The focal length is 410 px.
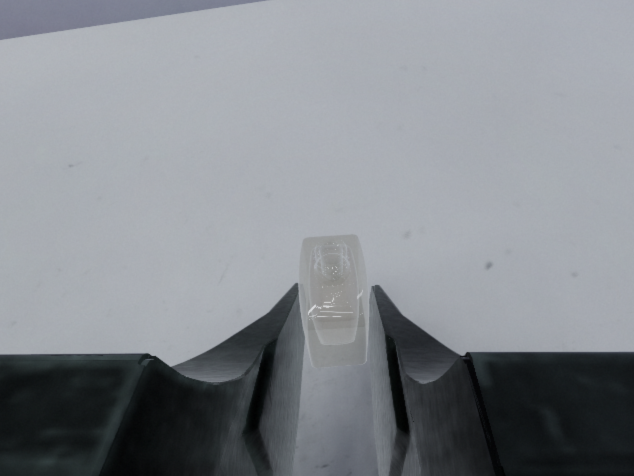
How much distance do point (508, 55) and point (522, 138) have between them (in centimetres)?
11.5

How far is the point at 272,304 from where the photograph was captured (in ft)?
0.68

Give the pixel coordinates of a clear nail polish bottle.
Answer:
(335, 265)

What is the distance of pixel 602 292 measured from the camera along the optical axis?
19.8cm

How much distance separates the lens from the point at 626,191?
236 millimetres

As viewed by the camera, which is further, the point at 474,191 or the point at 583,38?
the point at 583,38

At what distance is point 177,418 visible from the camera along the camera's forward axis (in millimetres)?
44

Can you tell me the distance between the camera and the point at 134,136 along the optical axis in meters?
0.30

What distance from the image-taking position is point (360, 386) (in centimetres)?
18.0

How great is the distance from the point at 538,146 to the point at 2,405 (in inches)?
11.79

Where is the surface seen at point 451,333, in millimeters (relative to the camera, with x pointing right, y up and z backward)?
(64, -45, -191)

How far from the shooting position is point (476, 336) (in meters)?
0.19

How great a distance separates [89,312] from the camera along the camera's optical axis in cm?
21.2

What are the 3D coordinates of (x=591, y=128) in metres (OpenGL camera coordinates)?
(0.194, 0.077, -0.274)

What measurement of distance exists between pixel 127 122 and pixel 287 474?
278mm

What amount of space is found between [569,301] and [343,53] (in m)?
0.27

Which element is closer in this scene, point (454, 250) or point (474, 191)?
point (454, 250)

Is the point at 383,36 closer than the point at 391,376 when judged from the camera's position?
No
